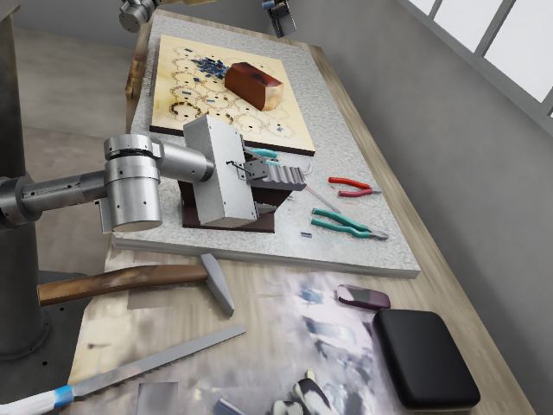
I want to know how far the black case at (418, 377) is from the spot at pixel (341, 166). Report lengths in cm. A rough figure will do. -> About 60 centimeters.
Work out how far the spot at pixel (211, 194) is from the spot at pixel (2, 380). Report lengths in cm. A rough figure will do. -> About 99 centimeters.
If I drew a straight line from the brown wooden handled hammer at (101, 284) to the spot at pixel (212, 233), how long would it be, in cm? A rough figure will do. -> About 22 centimeters apart.
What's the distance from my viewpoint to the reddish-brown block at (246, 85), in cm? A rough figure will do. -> Maybe 124 centimeters.
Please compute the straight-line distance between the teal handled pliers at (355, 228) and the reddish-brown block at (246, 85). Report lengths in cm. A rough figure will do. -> 54 centimeters or so.
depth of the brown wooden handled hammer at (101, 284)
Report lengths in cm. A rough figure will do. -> Somewhere near 69 centimeters.
